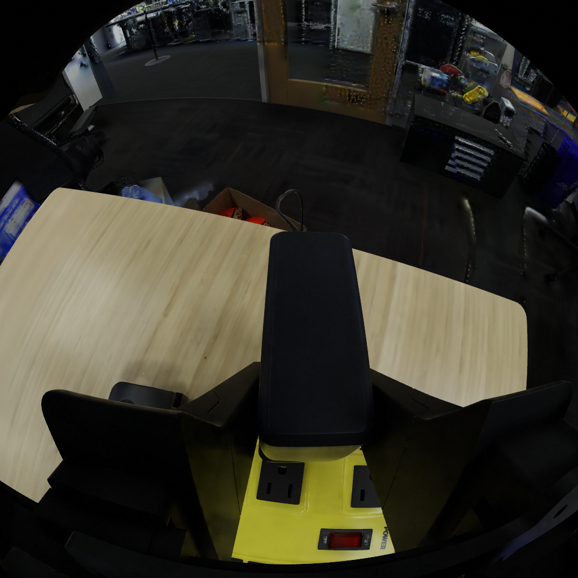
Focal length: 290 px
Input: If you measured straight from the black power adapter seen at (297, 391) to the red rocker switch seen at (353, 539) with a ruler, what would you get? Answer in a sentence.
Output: The real-world distance between the black power adapter seen at (297, 391) and the red rocker switch seen at (353, 539) is approximately 5.6 inches.
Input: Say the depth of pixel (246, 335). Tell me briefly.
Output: The camera sees pixel (246, 335) at a depth of 9.1 inches.
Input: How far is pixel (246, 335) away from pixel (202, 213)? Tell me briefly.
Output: The straight-line distance between pixel (246, 335) and pixel (202, 213) is 5.8 inches.
